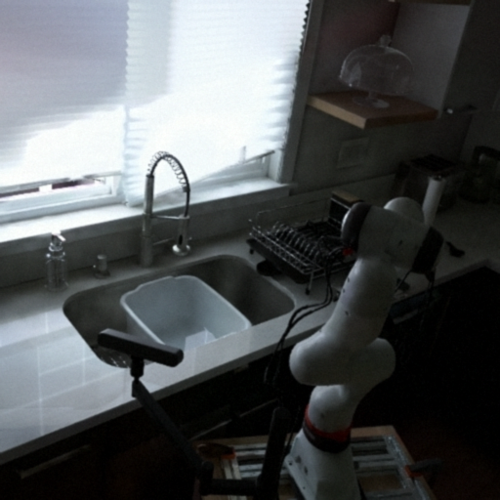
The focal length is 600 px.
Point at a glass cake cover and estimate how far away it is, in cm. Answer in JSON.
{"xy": [392, 75], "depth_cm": 210.3}
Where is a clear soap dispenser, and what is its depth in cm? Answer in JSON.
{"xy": [59, 274], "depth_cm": 182.6}
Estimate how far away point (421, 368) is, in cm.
261.2
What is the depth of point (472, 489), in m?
2.56
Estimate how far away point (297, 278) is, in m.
2.02
